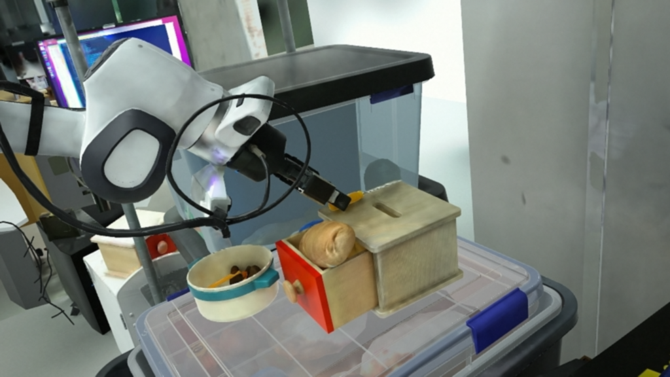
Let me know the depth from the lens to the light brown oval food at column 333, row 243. approx. 0.63 metres
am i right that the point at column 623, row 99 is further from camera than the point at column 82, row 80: yes
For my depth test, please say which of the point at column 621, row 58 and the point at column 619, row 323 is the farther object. the point at column 619, row 323
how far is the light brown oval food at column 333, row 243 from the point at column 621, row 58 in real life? approx. 1.02 metres
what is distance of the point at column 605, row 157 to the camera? approx. 1.40 metres
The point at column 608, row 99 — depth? approx. 1.34 metres
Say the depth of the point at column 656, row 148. approx. 1.29 metres
